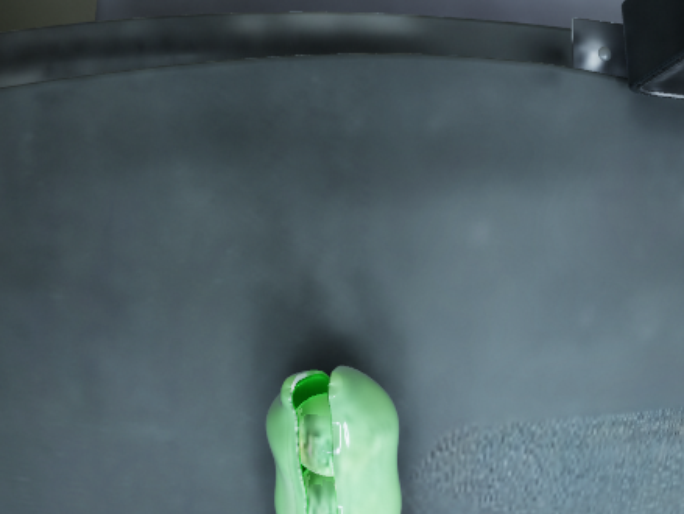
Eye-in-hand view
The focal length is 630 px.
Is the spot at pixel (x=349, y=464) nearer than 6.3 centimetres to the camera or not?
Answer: no
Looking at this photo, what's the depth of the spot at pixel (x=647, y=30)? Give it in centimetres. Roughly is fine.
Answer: 13 centimetres or so.
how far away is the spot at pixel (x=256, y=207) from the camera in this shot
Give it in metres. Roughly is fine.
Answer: It's 0.16 metres away.
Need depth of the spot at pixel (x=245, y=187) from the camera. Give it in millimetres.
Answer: It's about 164 millimetres away.
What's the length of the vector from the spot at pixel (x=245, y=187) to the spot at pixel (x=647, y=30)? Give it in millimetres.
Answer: 110 millimetres
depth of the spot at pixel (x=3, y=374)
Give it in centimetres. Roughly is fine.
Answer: About 17 centimetres.
